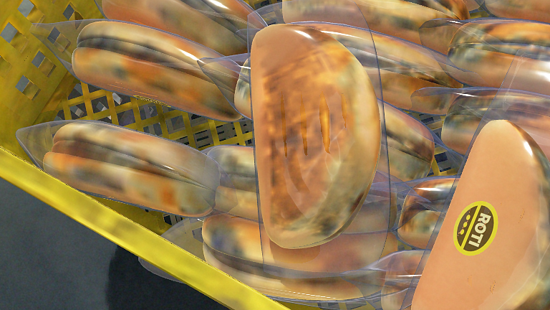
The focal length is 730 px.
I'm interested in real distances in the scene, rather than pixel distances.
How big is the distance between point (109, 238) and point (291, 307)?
17.2cm

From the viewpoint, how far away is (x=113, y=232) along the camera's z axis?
456mm

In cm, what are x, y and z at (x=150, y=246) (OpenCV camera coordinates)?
(-7.6, 5.6, 45.0)

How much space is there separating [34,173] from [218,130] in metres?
0.440

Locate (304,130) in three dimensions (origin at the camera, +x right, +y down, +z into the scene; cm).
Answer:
(1.9, -1.5, 46.6)

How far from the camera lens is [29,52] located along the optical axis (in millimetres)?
604

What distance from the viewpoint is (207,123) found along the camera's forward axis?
2.046 feet

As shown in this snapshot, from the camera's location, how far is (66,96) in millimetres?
653

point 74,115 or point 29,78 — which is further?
point 74,115

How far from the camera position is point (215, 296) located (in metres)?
0.435

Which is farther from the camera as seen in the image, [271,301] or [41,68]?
[41,68]

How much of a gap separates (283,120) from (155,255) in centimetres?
11.7

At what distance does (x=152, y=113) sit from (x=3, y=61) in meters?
0.267

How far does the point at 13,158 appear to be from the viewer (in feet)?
1.585

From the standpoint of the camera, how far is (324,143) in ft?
1.514

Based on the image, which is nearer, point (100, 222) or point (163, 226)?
point (100, 222)

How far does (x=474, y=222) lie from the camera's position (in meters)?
0.437
